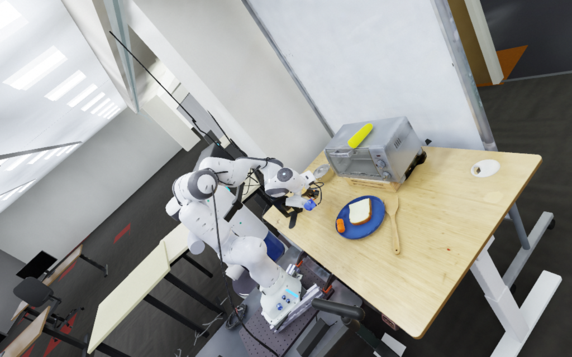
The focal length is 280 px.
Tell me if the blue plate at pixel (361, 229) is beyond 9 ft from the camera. No.
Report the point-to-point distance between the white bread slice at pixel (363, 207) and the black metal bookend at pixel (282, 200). 1.6 ft.
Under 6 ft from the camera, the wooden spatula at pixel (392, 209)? Yes.
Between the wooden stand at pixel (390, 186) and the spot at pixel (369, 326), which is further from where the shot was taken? The spot at pixel (369, 326).
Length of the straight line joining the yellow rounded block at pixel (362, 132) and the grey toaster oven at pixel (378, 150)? 0.4 ft.
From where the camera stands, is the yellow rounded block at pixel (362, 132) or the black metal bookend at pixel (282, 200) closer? The yellow rounded block.
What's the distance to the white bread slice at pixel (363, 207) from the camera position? 4.2 ft.
